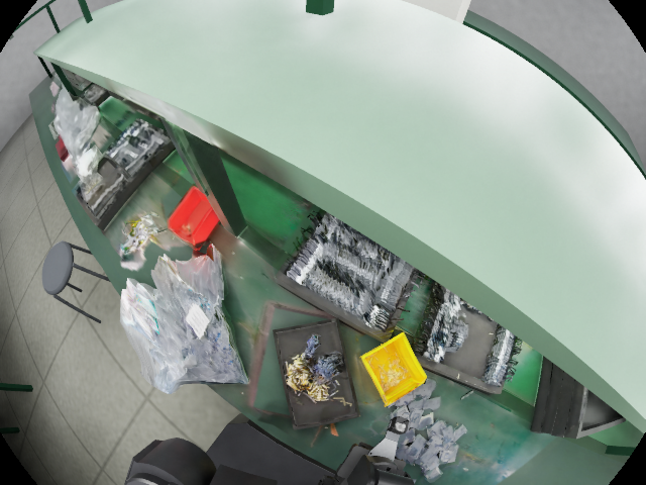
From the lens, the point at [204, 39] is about 0.31 metres away.
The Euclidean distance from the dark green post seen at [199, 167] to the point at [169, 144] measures 0.53 metres.
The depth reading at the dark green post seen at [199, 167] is 0.39 metres.
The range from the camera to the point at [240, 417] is 0.95 metres.
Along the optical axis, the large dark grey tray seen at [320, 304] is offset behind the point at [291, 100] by 0.32 metres.
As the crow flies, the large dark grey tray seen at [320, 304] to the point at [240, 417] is 0.86 metres.
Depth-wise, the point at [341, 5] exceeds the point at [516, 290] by 0.24 metres.
